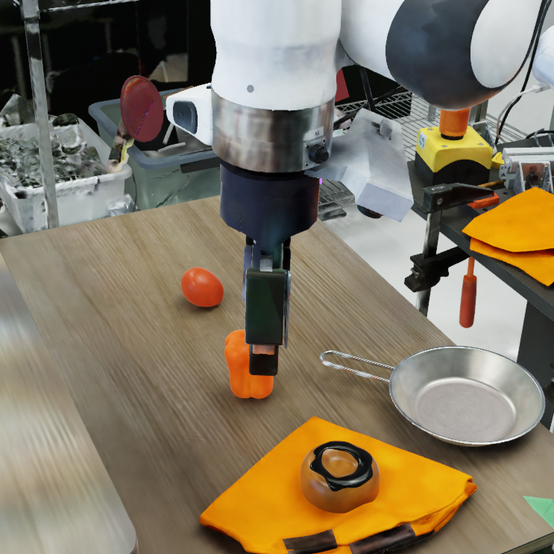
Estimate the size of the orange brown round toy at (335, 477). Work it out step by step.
Actual size ~ 6.2 cm
Edge pixels: (299, 477), (380, 477)
Size in pixels = 380 - 299 = 81 px
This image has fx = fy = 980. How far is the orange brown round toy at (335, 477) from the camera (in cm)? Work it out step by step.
Depth = focal length * actual size / size in pixels = 980 * 6.2 / 81 = 75.0 cm
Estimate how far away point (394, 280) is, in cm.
240.4
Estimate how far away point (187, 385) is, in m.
0.892
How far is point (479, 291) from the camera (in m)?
2.378
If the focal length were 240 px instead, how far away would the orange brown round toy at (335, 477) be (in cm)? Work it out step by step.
Depth = focal length * actual size / size in pixels = 240 * 6.2 / 81 = 18.4 cm
